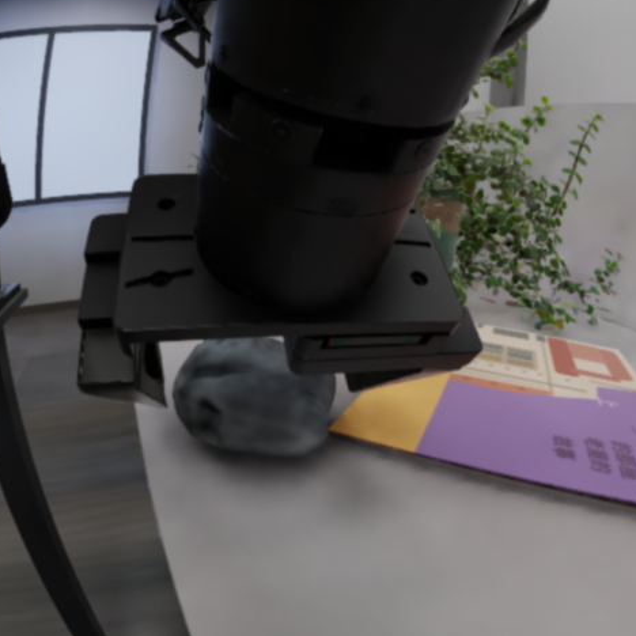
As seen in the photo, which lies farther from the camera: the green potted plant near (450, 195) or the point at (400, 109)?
green potted plant near (450, 195)
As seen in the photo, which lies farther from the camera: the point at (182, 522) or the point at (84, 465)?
point at (84, 465)
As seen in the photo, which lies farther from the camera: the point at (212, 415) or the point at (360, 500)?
point at (212, 415)
